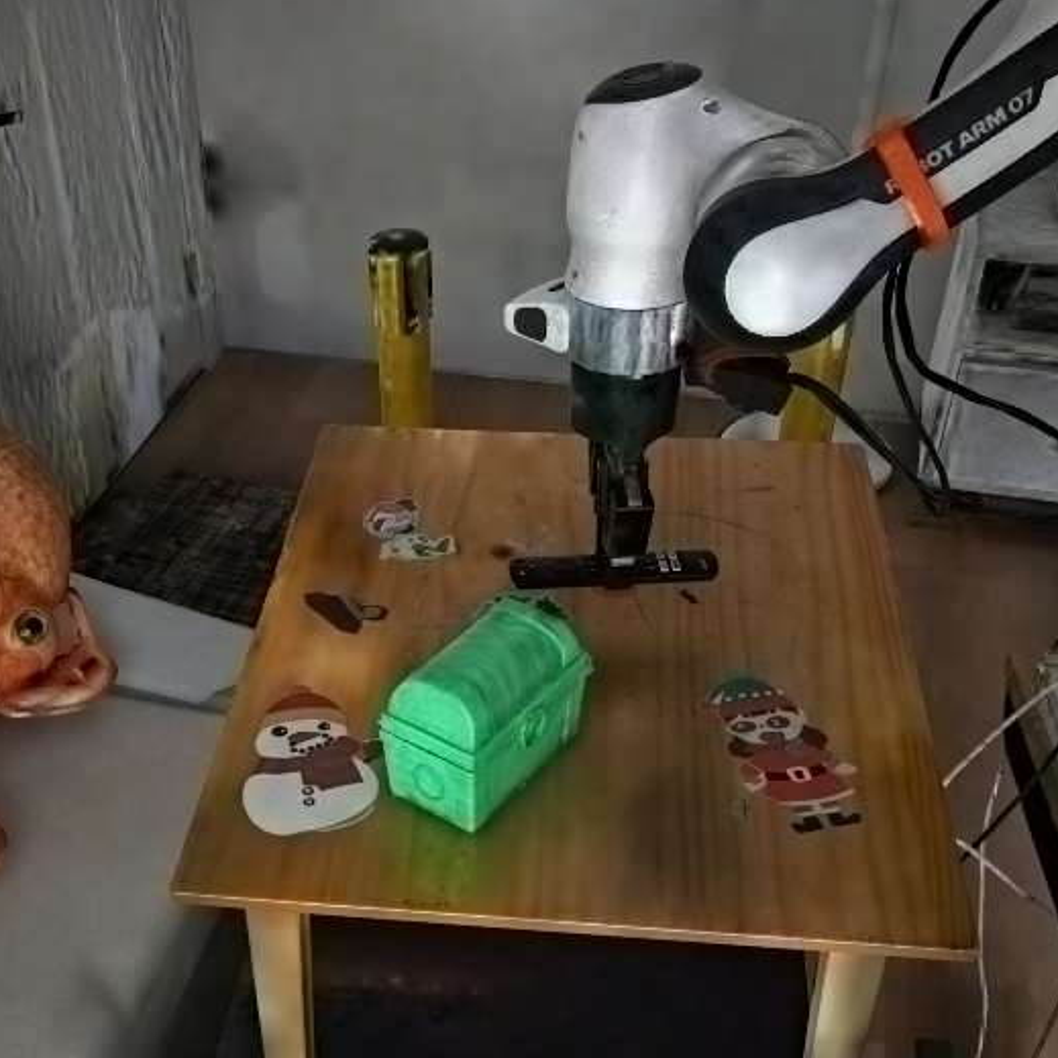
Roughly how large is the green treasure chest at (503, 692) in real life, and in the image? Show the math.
Real size ≈ 15.9 cm
Opposite edges: (399, 795), (570, 628)
Size in the image = sqrt((570 - 399)^2 + (795 - 628)^2) = 239 px
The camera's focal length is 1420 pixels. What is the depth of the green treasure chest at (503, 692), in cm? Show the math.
Depth = focal length * real size / size in the image = 1420 * 15.9 / 239 = 94.5 cm
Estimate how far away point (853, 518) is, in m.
1.21
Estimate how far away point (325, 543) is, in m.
1.20
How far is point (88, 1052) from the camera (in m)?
1.46
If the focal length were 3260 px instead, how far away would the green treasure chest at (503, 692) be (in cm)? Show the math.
Depth = focal length * real size / size in the image = 3260 * 15.9 / 239 = 216.9 cm
